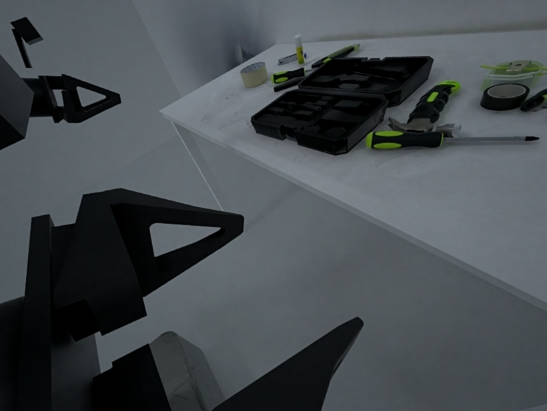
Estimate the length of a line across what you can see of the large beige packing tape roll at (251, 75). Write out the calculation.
Physical size: about 8.3 cm
Opposite edges: (241, 79), (266, 71)
Size in the image = sqrt((266 - 241)^2 + (79 - 71)^2) = 26 px
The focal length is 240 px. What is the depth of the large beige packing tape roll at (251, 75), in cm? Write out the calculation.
Depth = focal length * physical size / size in the image = 240 * 8.3 / 26 = 76.6 cm
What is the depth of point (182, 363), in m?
0.74
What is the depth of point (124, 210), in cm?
11.6
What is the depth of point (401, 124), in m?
0.39
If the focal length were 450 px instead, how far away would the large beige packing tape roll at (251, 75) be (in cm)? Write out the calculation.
Depth = focal length * physical size / size in the image = 450 * 8.3 / 26 = 143.7 cm
